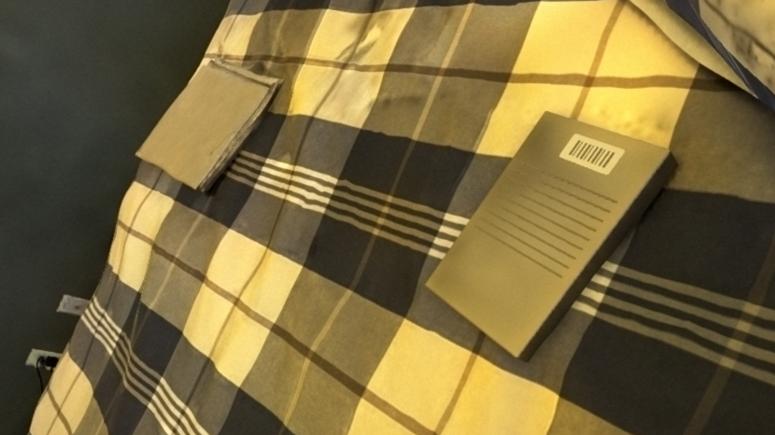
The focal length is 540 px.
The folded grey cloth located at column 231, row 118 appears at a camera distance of 73.5 cm.
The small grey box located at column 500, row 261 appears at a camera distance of 41.0 cm.
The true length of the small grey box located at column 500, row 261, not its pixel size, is 17.0 cm.
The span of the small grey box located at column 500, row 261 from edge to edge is 10.7 cm.
